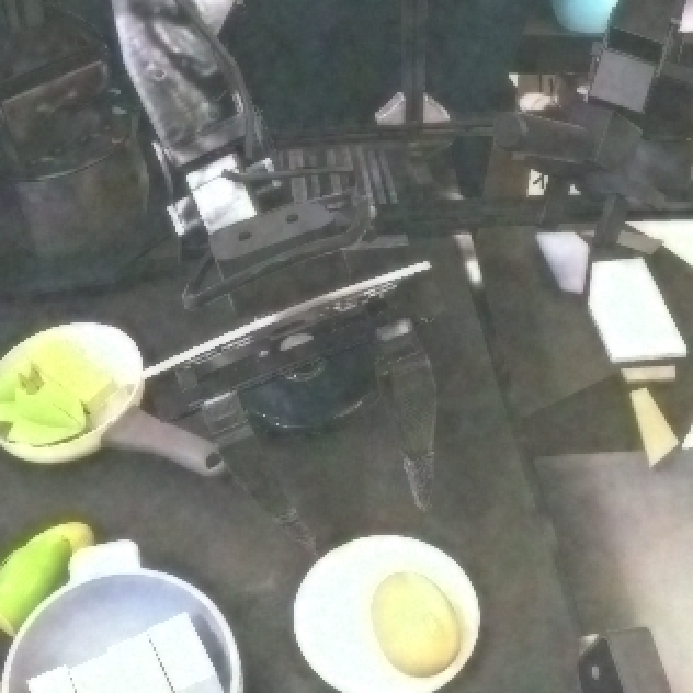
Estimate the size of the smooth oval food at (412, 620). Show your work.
Physical size ≈ 5.6 cm
Opposite edges: (389, 574), (438, 672)
Apparent size = √((438 − 389)² + (672 − 574)²) = 110 px
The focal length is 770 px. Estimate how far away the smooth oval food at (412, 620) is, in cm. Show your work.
Distance from the camera = focal length × physical size ÷ apparent size = 770 × 5.6 ÷ 110 = 39.2 cm
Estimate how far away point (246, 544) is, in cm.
44.6
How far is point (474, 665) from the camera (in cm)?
39.7
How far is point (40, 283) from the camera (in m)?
0.56
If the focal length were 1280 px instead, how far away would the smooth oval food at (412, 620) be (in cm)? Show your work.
Distance from the camera = focal length × physical size ÷ apparent size = 1280 × 5.6 ÷ 110 = 65.2 cm
